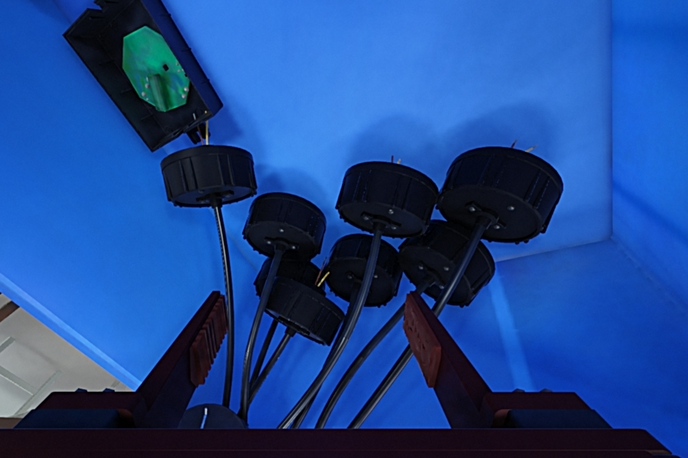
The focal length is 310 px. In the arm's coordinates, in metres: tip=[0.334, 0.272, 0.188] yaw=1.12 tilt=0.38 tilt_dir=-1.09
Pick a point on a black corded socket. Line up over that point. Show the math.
Black corded socket: at (228, 171)
Where the gripper would land: (346, 212)
Gap right in the picture ≈ -0.085 m
Gap up in the picture ≈ 0.031 m
Picture right, in the arm's axes = (cos(yaw), sin(yaw)) = (cos(1.12), sin(1.12)) = (0.436, 0.900)
Picture up, in the arm's axes = (-sin(yaw), cos(yaw)) = (-0.900, 0.436)
Move = gap right · picture right + gap up · picture up = -0.085 · (0.436, 0.900) + 0.031 · (-0.900, 0.436) = (-0.065, -0.063) m
Goal = tip + move = (0.334, 0.272) + (-0.065, -0.063) = (0.269, 0.209) m
Length of the move = √((-0.065)² + (-0.063)²) = 0.091 m
Already lined up (within 0.02 m)? 0.091 ≥ 0.02, so no
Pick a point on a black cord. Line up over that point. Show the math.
Black cord: at (385, 209)
Where the gripper would land: (346, 212)
Gap right in the picture ≈ 0.029 m
Gap up in the picture ≈ 0.016 m
Picture right, in the arm's axes = (cos(yaw), sin(yaw)) = (cos(1.12), sin(1.12)) = (0.436, 0.900)
Picture up, in the arm's axes = (-sin(yaw), cos(yaw)) = (-0.900, 0.436)
Move = gap right · picture right + gap up · picture up = 0.029 · (0.436, 0.900) + 0.016 · (-0.900, 0.436) = (-0.002, 0.033) m
Goal = tip + move = (0.334, 0.272) + (-0.002, 0.033) = (0.332, 0.305) m
Length of the move = √((-0.002)² + 0.033²) = 0.033 m
Already lined up (within 0.02 m)? 0.033 ≥ 0.02, so no
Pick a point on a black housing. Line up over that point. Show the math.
Black housing: at (155, 62)
Where the gripper would land: (346, 212)
Gap right in the picture ≈ -0.156 m
Gap up in the picture ≈ 0.090 m
Picture right, in the arm's axes = (cos(yaw), sin(yaw)) = (cos(1.12), sin(1.12)) = (0.436, 0.900)
Picture up, in the arm's axes = (-sin(yaw), cos(yaw)) = (-0.900, 0.436)
Move = gap right · picture right + gap up · picture up = -0.156 · (0.436, 0.900) + 0.090 · (-0.900, 0.436) = (-0.149, -0.101) m
Goal = tip + move = (0.334, 0.272) + (-0.149, -0.101) = (0.185, 0.171) m
Length of the move = √((-0.149)² + (-0.101)²) = 0.180 m
Already lined up (within 0.02 m)? 0.180 ≥ 0.02, so no
